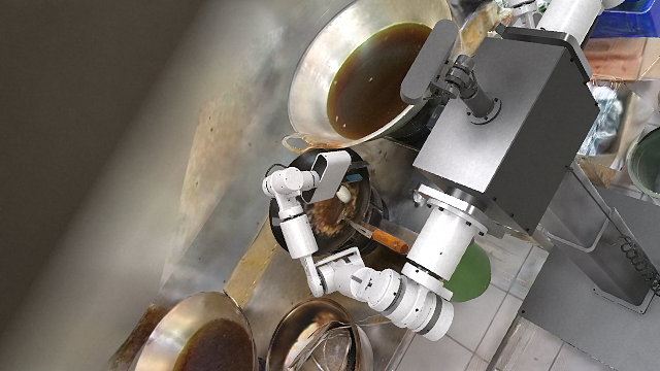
Which one is deeper in the image, pixel (641, 47) or the metal spatula @ (337, 212)?
pixel (641, 47)
between pixel (482, 130) and pixel (460, 8) which is further from camera
pixel (460, 8)
Which is the far one, pixel (213, 225) or pixel (22, 297)?
pixel (213, 225)
If I drew a straight line from pixel (22, 297) to the metal spatula @ (337, 212), how long would it be? (Unit: metres) No need to be exact. Just the number.
1.1
